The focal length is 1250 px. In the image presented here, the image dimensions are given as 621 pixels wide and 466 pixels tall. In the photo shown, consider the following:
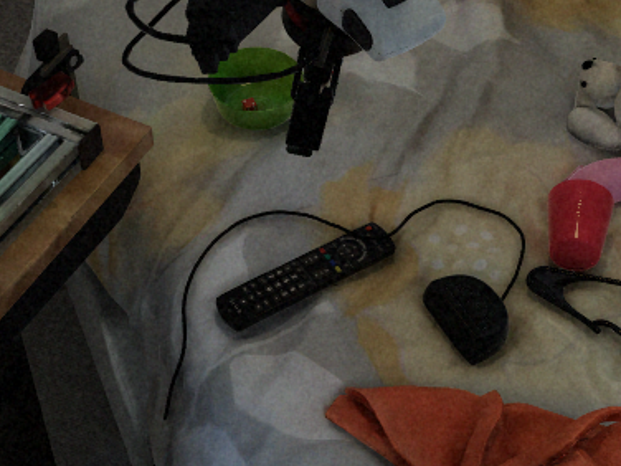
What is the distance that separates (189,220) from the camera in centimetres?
146.3

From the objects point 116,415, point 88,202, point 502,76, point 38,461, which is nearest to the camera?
point 88,202

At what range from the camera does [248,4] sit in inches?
35.39

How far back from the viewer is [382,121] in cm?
155.1

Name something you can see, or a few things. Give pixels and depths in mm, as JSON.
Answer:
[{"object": "black remote control", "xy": [273, 283], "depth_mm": 1372}, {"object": "red cup", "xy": [582, 218], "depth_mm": 1389}, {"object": "black clothes hanger", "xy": [549, 281], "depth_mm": 1387}]

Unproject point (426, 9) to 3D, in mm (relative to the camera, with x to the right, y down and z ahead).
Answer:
(83, -160, 891)

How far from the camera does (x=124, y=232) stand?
150.0cm

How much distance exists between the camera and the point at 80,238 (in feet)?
4.56

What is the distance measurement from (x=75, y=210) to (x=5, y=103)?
0.553ft

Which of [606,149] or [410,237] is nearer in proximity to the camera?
[410,237]

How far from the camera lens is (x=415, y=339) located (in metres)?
1.34

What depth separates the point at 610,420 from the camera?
1209 millimetres

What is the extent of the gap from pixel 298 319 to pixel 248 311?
0.179 feet

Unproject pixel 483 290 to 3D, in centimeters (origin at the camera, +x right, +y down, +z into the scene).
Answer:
(18.6, 6.2, 135.0)

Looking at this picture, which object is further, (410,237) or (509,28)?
(509,28)

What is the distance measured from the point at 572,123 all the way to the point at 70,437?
3.223ft

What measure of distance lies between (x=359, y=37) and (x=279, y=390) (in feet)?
1.64

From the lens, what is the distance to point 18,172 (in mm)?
1324
